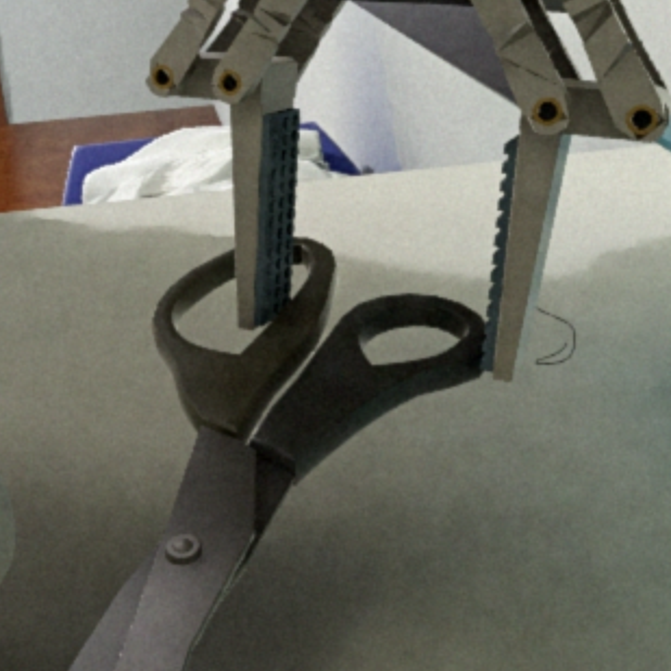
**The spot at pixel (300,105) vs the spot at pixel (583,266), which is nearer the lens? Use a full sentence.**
The spot at pixel (300,105) and the spot at pixel (583,266) differ in depth, and the closer of them is the spot at pixel (583,266).

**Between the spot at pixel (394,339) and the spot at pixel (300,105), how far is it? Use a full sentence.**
The 3D distance between the spot at pixel (300,105) and the spot at pixel (394,339) comes to 1683 millimetres.

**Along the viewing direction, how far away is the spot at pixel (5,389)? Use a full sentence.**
The photo places the spot at pixel (5,389) at a depth of 354 millimetres.

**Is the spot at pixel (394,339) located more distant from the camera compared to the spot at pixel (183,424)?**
Yes.

